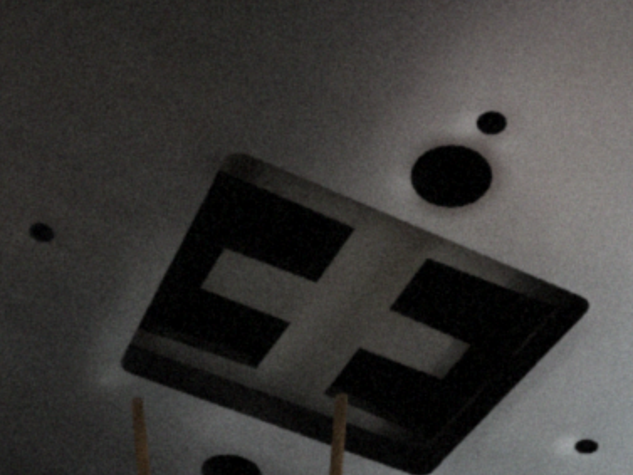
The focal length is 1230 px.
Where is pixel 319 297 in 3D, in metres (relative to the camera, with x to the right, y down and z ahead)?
(0.000, 0.008, 0.158)

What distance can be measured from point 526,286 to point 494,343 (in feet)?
0.069

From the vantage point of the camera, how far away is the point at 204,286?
0.521 ft

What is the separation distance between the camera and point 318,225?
16.1 centimetres

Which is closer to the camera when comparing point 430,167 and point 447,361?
point 430,167

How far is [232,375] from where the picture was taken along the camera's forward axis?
0.170 metres

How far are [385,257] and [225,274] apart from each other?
0.021 meters

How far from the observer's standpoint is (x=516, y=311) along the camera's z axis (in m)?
0.168

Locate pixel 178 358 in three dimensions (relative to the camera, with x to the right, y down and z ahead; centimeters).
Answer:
(-1.9, 1.7, 16.9)

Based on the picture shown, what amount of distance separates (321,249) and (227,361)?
0.021 m

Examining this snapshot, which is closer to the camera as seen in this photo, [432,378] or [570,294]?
[570,294]

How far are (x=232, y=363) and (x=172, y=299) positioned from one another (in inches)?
0.51

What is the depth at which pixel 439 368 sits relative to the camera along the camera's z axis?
166 mm

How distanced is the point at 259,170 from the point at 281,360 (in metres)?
0.033

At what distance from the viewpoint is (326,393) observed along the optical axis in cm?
17.2

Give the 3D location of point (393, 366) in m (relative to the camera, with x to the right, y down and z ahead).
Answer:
(0.011, 0.019, 0.178)

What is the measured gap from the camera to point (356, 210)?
14.8cm

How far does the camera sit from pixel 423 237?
150mm

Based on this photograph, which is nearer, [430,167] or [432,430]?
[430,167]

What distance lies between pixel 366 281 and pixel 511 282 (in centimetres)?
1.8

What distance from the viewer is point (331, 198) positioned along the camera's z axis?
147mm
